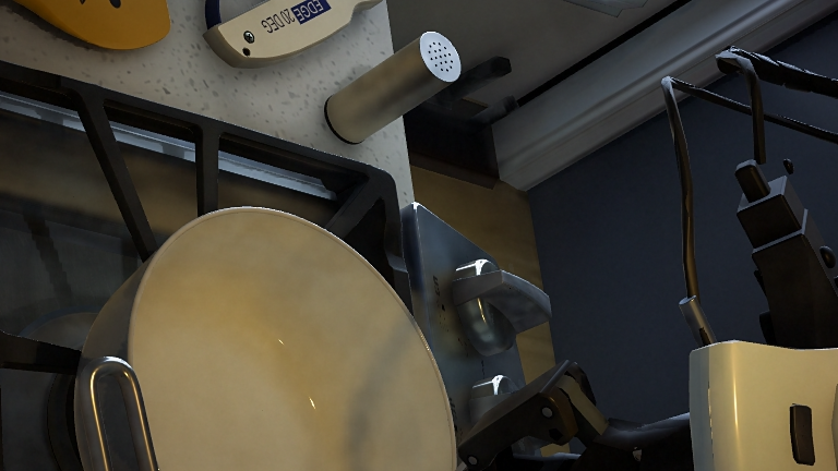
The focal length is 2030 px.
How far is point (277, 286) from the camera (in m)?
0.936
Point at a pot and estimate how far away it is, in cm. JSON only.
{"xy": [100, 445], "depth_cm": 71.9}
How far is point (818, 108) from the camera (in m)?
2.389
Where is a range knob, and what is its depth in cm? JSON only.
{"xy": [486, 286], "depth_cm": 108.3}
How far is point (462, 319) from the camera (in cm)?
108.9
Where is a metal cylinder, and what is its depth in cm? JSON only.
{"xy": [416, 70], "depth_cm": 106.7}
